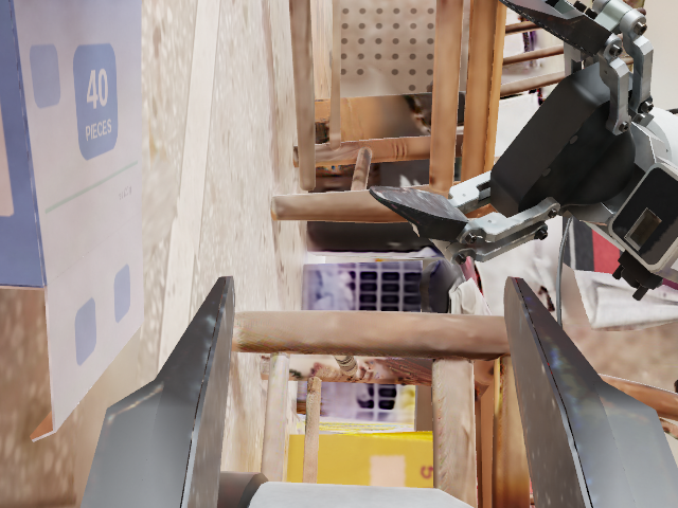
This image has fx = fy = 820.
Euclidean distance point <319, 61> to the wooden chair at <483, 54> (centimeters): 76.4
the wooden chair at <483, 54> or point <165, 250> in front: point <165, 250>
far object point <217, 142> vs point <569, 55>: point <217, 142>
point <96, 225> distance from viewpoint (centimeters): 32.4
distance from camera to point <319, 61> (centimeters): 175.4
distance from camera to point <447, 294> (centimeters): 149.1
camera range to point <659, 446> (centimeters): 9.8
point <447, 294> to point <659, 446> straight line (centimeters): 140.3
